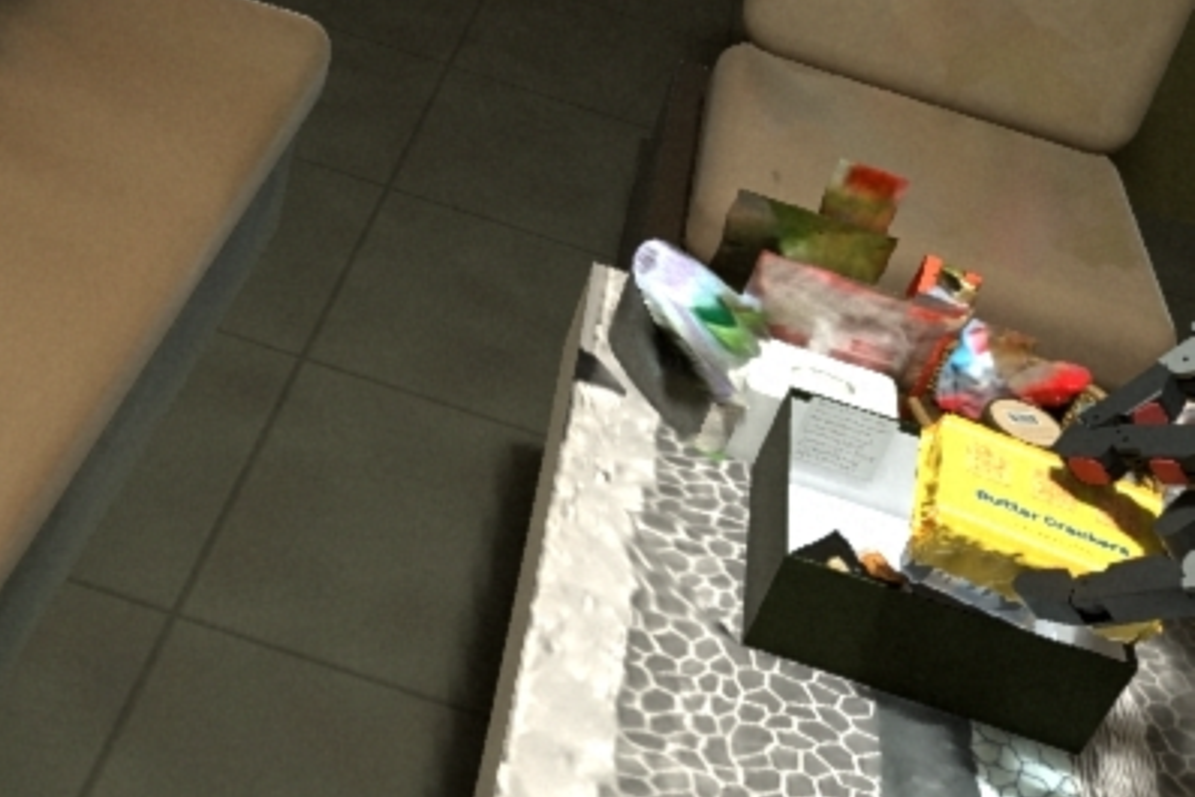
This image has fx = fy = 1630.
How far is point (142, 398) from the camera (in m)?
2.099
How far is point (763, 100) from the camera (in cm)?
260.5
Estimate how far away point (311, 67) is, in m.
2.376
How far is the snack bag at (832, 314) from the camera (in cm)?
179.2
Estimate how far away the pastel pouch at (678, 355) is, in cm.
184.1
